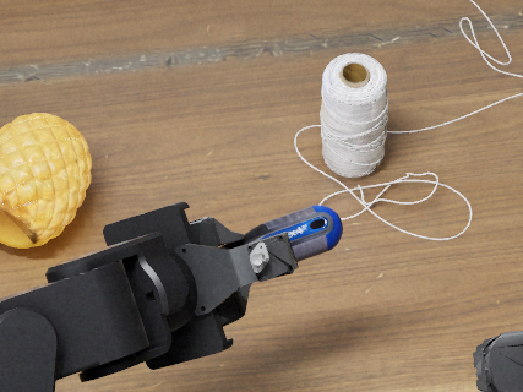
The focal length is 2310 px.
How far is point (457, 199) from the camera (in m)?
1.853
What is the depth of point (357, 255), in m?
1.818
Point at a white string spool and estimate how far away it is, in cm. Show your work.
Position in the image: (347, 82)
Opposite edges: (319, 115), (386, 115)
Apparent span = 386 - 319 = 67 px
True span ≈ 5.3 cm
Distance = focal length · true span / apparent span = 2310 · 5.3 / 67 = 182.7 cm
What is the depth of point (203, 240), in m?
1.530
